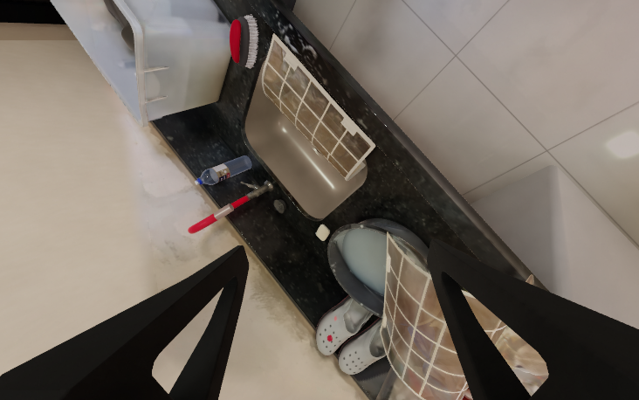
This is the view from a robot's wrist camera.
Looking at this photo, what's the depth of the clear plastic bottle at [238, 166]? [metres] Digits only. 0.926
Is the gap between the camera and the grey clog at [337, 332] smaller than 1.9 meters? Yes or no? Yes
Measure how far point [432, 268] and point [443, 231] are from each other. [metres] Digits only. 0.536
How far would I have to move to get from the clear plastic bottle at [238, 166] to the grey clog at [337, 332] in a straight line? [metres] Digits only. 0.700
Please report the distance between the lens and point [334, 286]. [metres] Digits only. 0.949
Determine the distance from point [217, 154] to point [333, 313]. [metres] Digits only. 0.777
